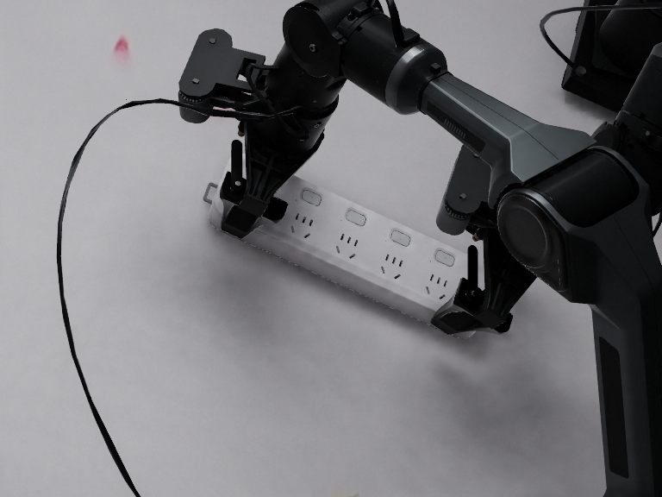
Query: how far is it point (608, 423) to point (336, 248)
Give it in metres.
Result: 0.35
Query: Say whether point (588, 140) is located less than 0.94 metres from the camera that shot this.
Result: no
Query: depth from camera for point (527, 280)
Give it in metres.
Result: 1.98
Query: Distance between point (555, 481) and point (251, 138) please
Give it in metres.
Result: 0.39
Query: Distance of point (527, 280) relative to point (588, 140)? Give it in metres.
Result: 0.25
